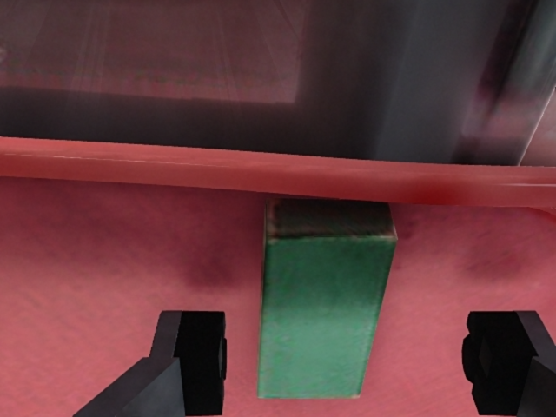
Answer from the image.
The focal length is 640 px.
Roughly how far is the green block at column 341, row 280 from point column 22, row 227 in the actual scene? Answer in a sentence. From the green block at column 341, row 280 to point column 22, row 227 it is 76 mm.
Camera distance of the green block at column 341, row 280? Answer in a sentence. Seen from the camera, the green block at column 341, row 280 lies at a depth of 147 mm.
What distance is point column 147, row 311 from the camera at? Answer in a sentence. The camera's distance to point column 147, row 311 comes out to 172 mm.
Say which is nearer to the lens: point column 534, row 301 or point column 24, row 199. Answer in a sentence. Measured from the camera, the closer of point column 534, row 301 and point column 24, row 199 is point column 24, row 199.
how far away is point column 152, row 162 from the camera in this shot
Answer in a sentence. Along the camera's viewing axis, point column 152, row 162 is 121 mm out.
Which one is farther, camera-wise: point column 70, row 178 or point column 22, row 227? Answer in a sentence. Looking at point column 70, row 178 and point column 22, row 227, the one further back is point column 22, row 227.
